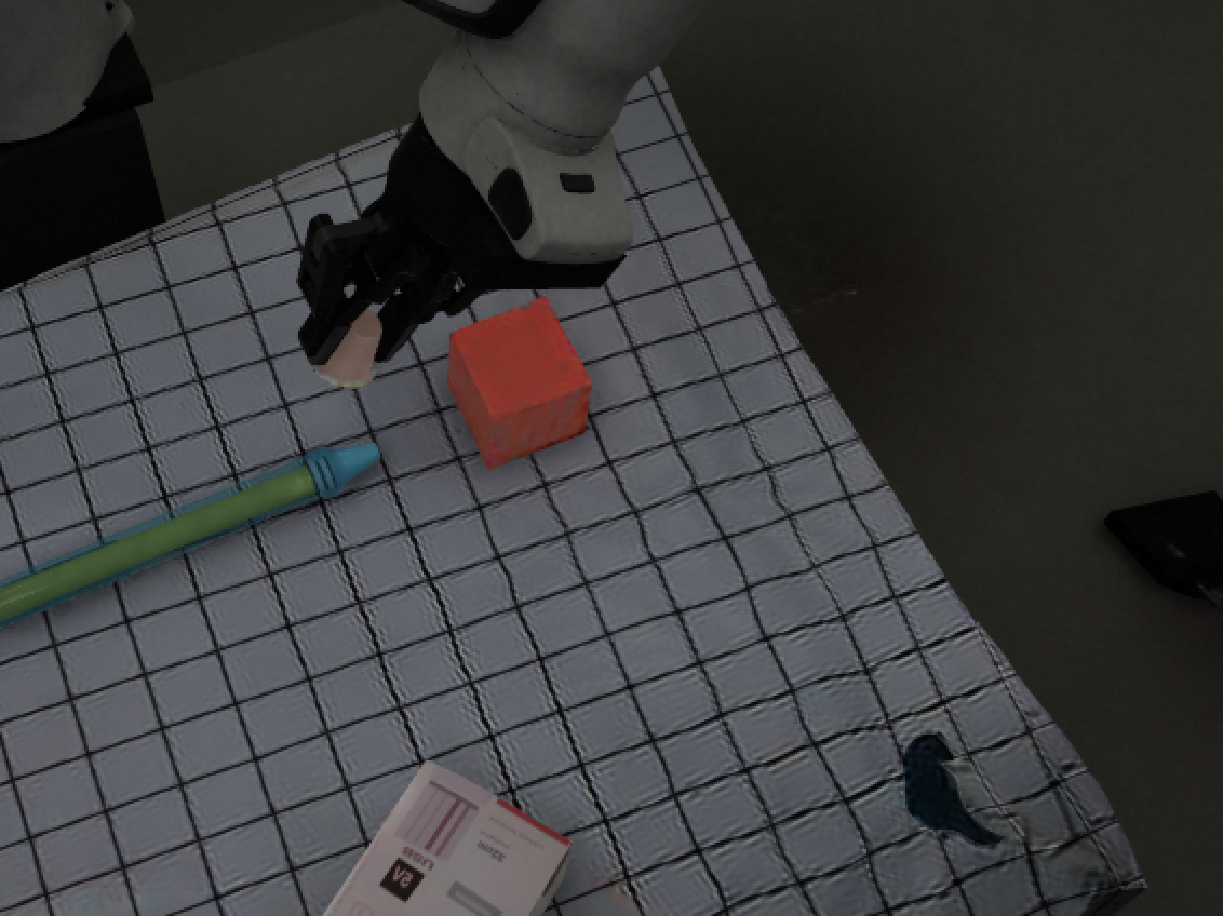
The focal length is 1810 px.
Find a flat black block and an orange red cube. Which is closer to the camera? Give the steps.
Flat black block: pixel (1159, 536), depth ≈ 195.0 cm
Orange red cube: pixel (523, 357), depth ≈ 115.6 cm
Comparison: 115.6 < 195.0
Answer: orange red cube
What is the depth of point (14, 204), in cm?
132.2
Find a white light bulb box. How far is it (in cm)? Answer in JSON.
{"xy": [465, 882], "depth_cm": 101.2}
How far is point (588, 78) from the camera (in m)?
0.836
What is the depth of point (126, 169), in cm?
134.3
